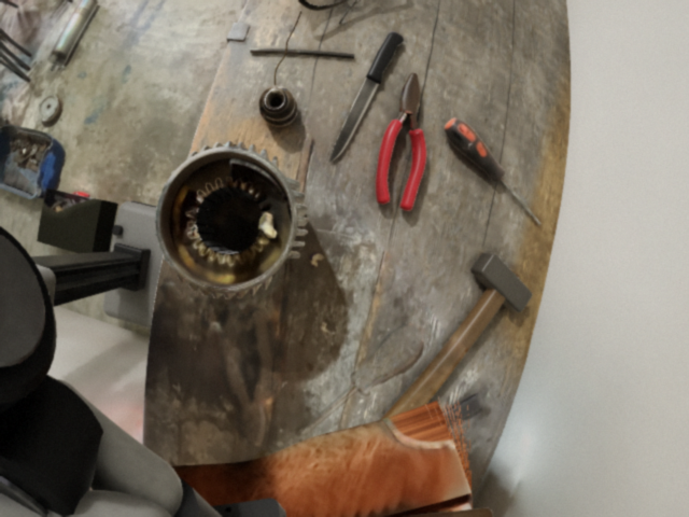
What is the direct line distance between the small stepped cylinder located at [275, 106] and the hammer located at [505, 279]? Approx. 37.3cm
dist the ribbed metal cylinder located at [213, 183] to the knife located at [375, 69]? Approx. 26.1cm
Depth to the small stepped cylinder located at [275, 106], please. Approx. 38.7cm
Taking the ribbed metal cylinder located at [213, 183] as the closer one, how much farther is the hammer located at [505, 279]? Approx. 12.6cm
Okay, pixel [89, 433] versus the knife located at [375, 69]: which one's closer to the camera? Pixel [89, 433]
